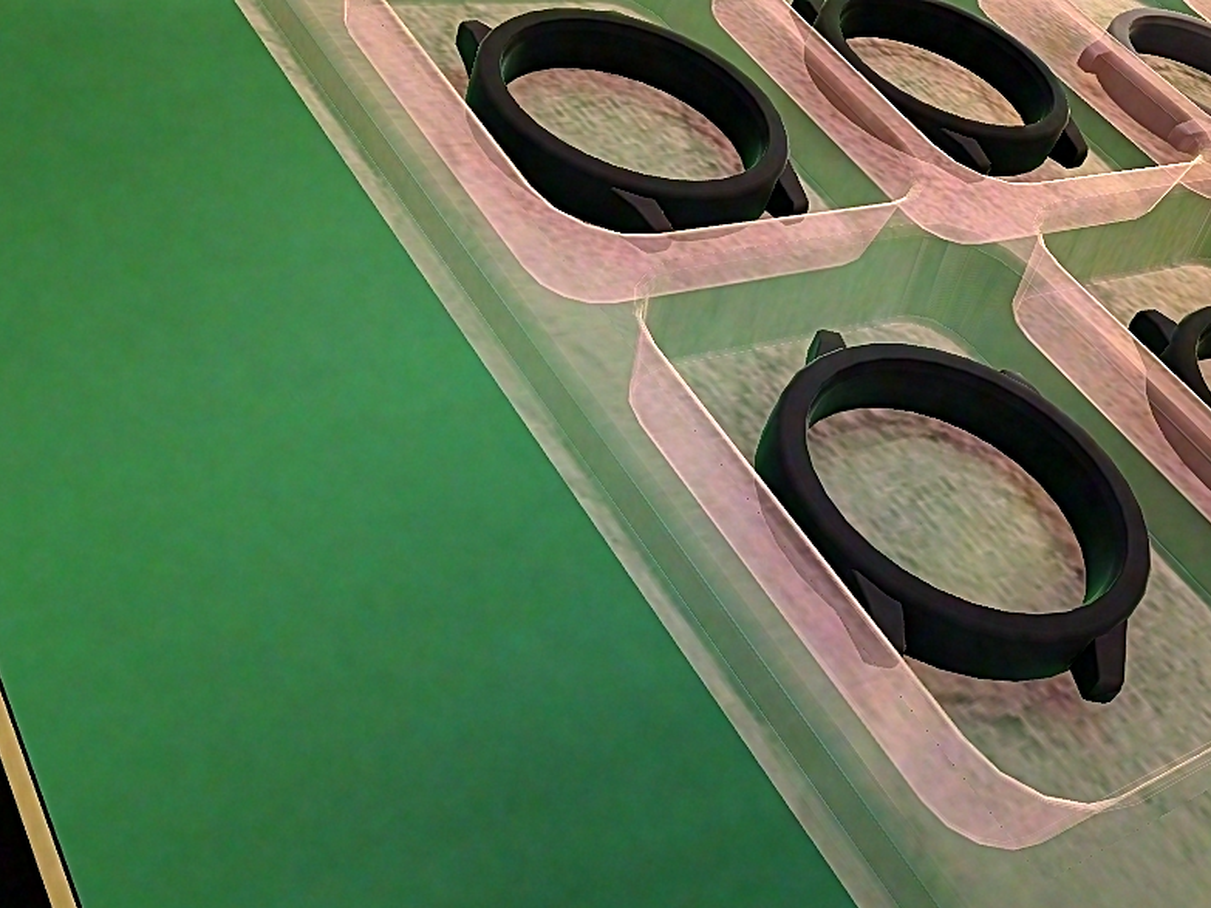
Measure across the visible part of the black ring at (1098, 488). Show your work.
Actual span ≈ 5.0 cm
Edge pixels: (754, 464), (1150, 560)
Span in the image = sqrt((1150 - 754)^2 + (560 - 464)^2) = 407 px
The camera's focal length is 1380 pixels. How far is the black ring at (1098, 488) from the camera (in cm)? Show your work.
Depth = focal length * actual span / span in the image = 1380 * 5.0 / 407 = 17.0 cm
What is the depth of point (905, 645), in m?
0.158
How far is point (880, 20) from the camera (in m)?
0.271
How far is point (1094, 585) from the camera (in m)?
0.174
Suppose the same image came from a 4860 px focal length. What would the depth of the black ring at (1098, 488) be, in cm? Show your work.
Depth = focal length * actual span / span in the image = 4860 * 5.0 / 407 = 59.7 cm
